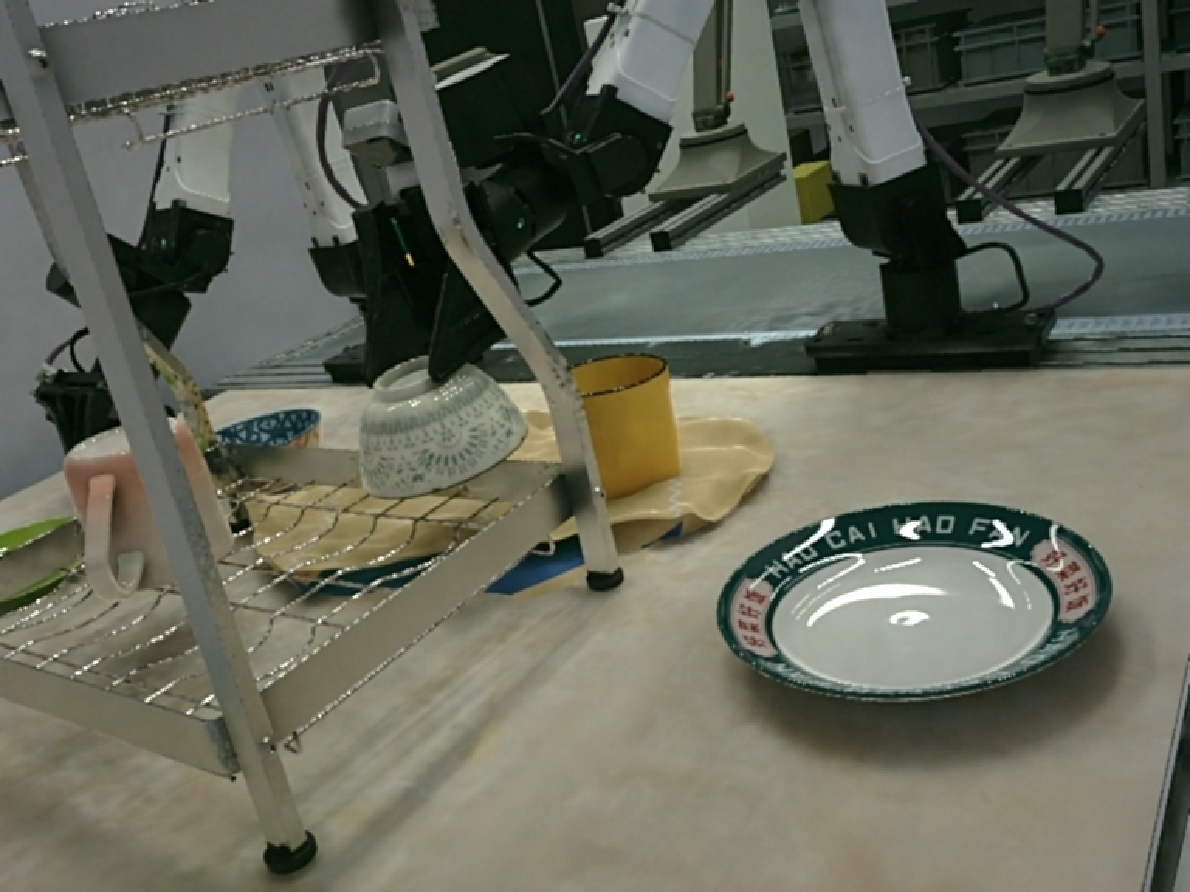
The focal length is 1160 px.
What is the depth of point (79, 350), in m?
1.343
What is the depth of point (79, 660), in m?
0.794
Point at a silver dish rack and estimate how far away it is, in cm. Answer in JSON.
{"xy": [48, 75], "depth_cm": 41.6}
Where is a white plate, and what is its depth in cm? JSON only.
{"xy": [890, 600], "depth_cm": 62.4}
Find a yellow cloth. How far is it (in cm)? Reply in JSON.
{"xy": [710, 474], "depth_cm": 82.0}
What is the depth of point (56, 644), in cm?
82.7
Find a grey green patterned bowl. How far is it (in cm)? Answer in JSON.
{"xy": [468, 431], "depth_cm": 72.2}
